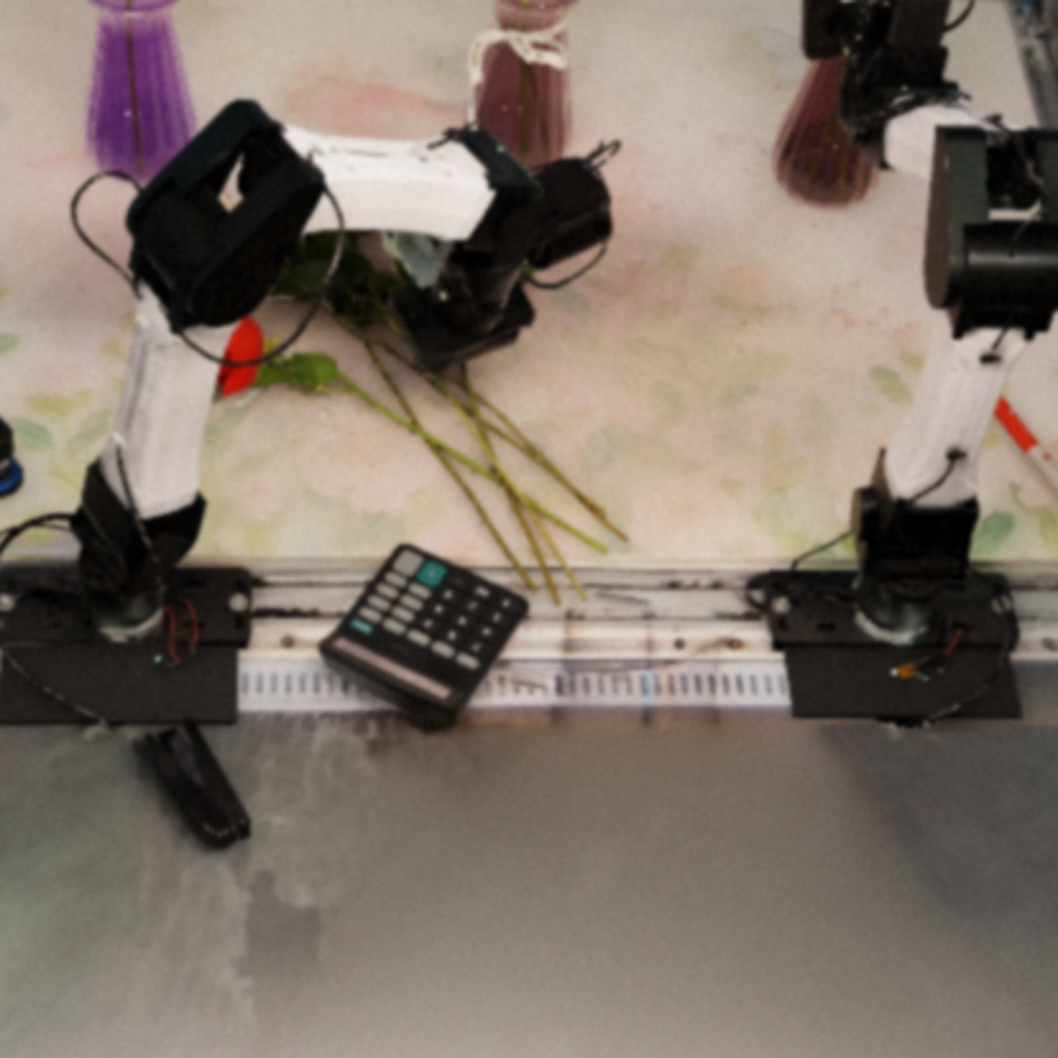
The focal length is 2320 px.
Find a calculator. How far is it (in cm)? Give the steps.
Location: (402, 647)
Edge pixels: (363, 592), (487, 672)
Size in the image = sqrt((487 - 363)**2 + (672 - 592)**2) = 148 px
Physical size ~ 12.1 cm
Depth = focal length * physical size / size in the image = 2320 * 12.1 / 148 = 189.7 cm
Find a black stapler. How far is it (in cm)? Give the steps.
Location: (213, 816)
Edge pixels: (166, 801), (221, 769)
Size in the image = sqrt((221 - 166)**2 + (801 - 769)**2) = 64 px
Physical size ~ 4.6 cm
Depth = focal length * physical size / size in the image = 2320 * 4.6 / 64 = 166.8 cm
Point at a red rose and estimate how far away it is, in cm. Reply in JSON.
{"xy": [272, 374], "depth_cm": 195.3}
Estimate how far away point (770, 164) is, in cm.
219.1
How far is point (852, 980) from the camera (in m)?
1.669
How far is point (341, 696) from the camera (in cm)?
178.6
